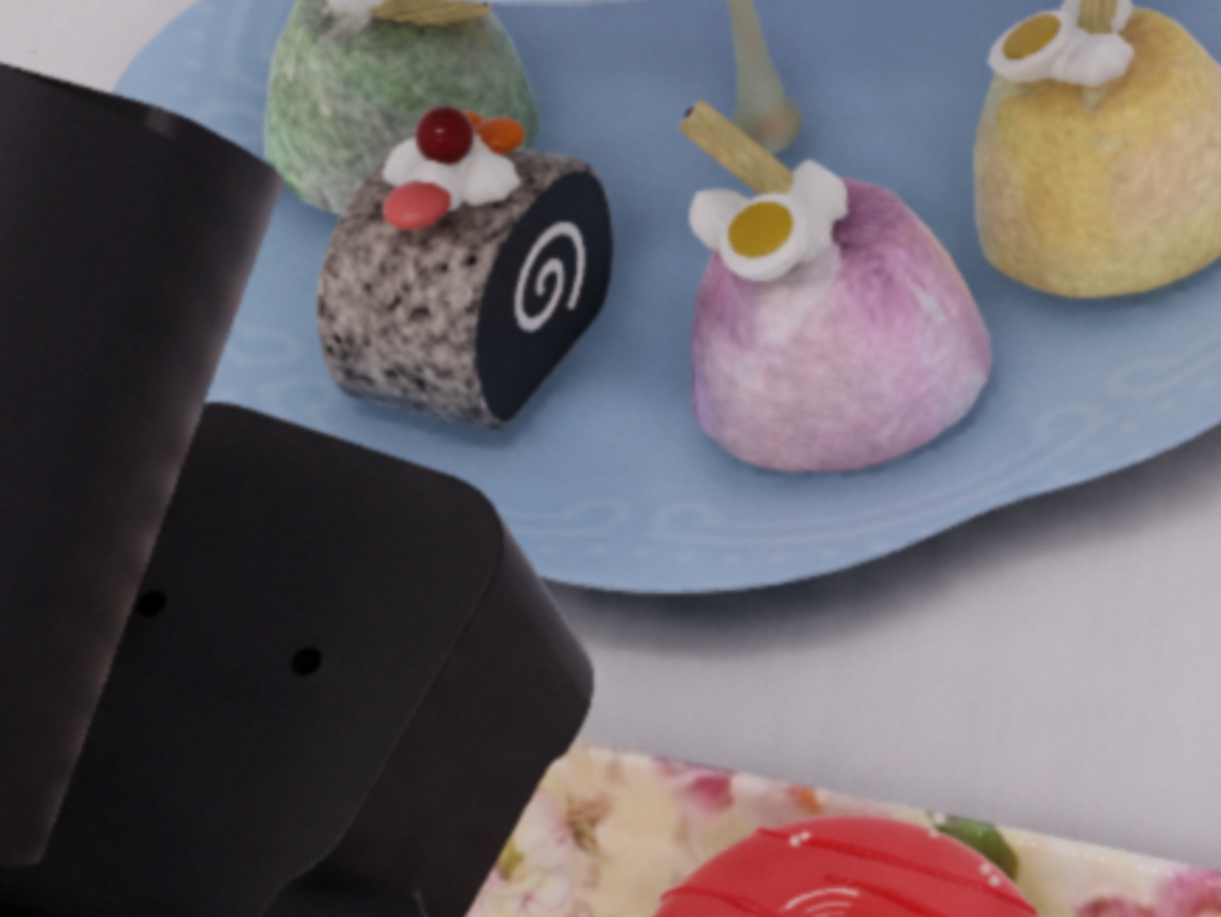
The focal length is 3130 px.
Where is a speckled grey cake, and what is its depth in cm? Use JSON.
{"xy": [448, 322], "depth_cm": 55.1}
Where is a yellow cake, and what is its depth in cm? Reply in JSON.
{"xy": [1135, 136], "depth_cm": 55.4}
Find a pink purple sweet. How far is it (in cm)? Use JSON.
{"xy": [797, 355], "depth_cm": 54.0}
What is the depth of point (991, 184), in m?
0.57
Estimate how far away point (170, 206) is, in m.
0.24
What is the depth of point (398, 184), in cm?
56.4
